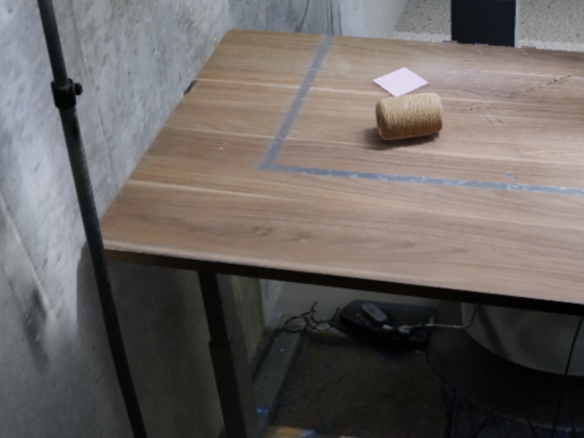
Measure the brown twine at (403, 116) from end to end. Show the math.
True size ≈ 11.7 cm
Endpoints: (377, 120), (441, 111)
Size in pixels = sqrt((441 - 377)^2 + (120 - 111)^2) = 65 px
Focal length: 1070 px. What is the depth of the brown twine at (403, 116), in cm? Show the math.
Distance = focal length * true size / size in pixels = 1070 * 11.7 / 65 = 192.6 cm
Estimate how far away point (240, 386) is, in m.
2.261
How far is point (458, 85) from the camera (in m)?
2.014
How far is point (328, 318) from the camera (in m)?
2.766
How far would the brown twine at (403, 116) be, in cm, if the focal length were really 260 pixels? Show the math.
Distance = focal length * true size / size in pixels = 260 * 11.7 / 65 = 46.8 cm
